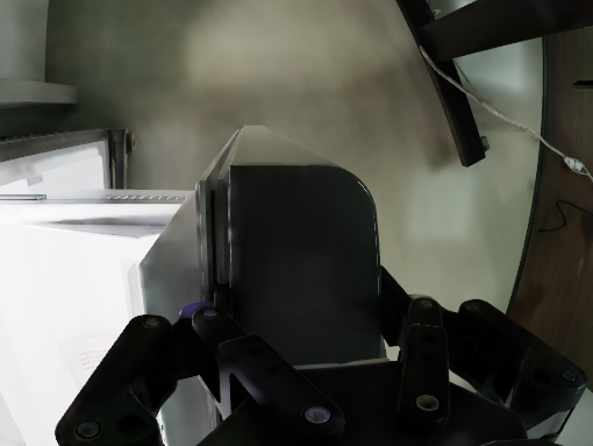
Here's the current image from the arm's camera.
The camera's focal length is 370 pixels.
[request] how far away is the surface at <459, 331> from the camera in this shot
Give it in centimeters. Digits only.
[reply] 12.2
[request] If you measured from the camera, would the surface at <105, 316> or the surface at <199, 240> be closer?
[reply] surface at <199, 240>
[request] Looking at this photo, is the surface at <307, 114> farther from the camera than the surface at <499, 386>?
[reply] Yes.
